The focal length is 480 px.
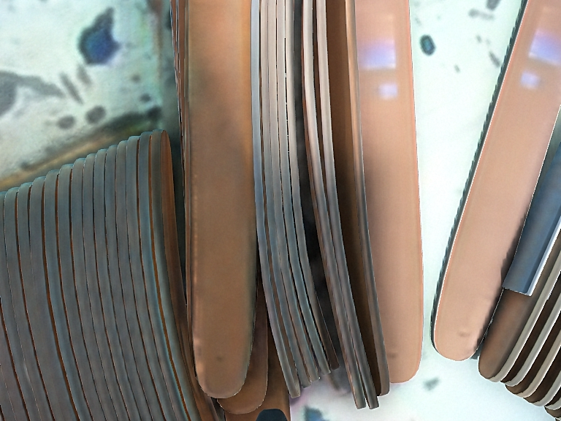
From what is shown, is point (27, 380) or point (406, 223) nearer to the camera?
point (27, 380)

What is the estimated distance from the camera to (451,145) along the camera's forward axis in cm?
16.5

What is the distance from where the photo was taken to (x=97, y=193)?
0.467 feet

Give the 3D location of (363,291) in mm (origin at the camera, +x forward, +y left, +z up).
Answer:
(146, -25, -25)

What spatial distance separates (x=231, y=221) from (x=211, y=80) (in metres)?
0.043

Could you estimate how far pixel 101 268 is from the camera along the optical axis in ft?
0.461

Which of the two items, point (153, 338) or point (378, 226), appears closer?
point (153, 338)

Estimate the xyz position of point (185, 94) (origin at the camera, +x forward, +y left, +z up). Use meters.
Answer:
(0.147, 0.029, 0.036)

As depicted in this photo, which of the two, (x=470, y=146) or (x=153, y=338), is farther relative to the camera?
(x=470, y=146)

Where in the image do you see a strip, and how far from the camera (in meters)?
(65, 194), 0.143 meters

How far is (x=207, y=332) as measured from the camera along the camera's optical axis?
5.63 inches

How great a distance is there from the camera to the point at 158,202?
0.467 ft

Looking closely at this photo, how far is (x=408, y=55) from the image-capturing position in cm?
16.2

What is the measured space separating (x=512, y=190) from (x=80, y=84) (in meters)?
0.150

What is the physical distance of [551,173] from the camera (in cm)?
16.2

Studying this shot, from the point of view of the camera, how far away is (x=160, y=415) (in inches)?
5.50

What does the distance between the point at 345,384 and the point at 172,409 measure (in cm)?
5.9
